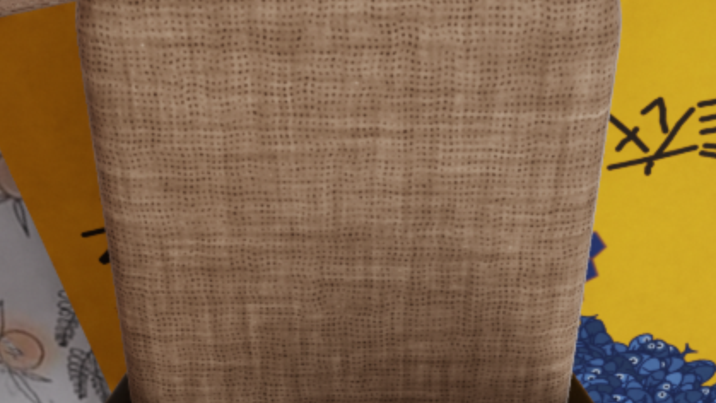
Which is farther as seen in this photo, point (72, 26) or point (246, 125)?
point (72, 26)

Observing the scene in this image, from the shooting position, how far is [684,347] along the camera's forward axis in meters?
0.227

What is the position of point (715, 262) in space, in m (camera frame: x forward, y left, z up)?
(0.215, -0.065, -0.011)

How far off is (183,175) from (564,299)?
49mm

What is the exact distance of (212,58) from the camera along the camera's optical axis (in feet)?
0.409

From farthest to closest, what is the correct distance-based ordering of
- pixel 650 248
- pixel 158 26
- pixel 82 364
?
pixel 82 364 > pixel 650 248 > pixel 158 26

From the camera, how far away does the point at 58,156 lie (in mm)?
204

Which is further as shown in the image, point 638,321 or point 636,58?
point 638,321

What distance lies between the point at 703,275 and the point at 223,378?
104 mm

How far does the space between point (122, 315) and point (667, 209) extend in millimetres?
105

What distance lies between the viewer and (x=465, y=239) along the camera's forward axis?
139 mm

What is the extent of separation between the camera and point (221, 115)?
12.9 cm

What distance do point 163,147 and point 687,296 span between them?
12.4 cm

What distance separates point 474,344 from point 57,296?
13.8 cm

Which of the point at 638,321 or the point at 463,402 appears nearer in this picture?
the point at 463,402

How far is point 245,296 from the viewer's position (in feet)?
0.473

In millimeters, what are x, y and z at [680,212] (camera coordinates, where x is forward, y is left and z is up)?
(209, -58, -2)

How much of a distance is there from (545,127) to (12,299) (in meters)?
0.166

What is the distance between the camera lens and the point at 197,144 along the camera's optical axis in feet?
0.430

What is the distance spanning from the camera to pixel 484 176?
0.134 metres

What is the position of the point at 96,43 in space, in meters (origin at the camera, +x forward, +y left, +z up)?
(0.125, 0.028, 0.017)

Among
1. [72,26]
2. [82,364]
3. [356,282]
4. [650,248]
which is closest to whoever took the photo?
[356,282]

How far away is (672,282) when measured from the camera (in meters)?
0.218
